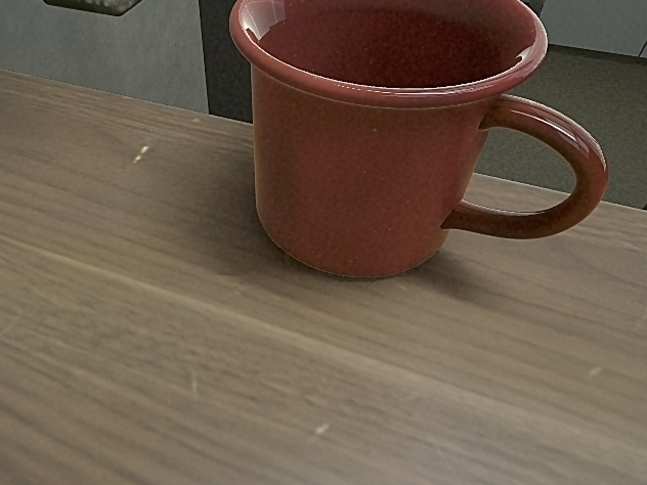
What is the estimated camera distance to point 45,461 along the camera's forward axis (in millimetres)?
135

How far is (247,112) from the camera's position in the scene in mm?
533

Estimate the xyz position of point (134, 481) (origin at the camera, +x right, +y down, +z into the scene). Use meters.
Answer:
(-0.051, 0.064, 0.135)

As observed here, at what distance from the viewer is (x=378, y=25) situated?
19.4cm

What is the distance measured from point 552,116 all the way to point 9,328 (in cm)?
17.9

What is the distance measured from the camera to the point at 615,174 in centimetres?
167.2

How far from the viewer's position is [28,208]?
0.198 meters

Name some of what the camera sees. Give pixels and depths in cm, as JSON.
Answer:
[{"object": "red cup", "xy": [384, 141], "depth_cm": 14.1}]

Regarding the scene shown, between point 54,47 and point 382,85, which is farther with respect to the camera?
point 54,47

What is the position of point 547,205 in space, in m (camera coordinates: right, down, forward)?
(0.092, -0.016, 0.225)

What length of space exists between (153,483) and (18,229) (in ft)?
0.383

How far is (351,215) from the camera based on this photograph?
163 mm

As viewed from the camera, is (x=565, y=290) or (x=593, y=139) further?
(x=565, y=290)

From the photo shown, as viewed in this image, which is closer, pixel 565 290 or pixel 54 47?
pixel 565 290

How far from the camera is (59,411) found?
145mm

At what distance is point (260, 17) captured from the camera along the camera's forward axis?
164 millimetres

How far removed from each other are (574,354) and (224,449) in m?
0.115
